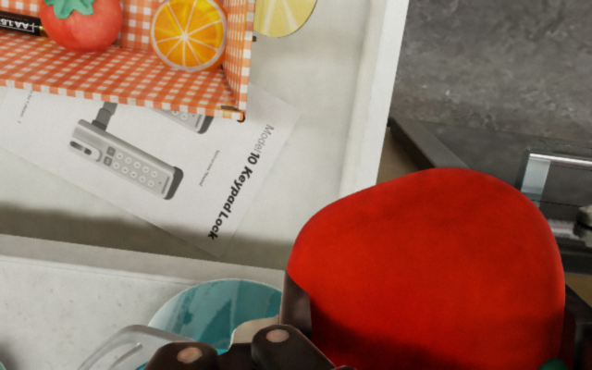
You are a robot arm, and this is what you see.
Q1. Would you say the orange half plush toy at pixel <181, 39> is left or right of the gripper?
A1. left

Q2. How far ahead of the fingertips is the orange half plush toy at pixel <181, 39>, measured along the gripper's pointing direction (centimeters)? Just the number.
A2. 23.6

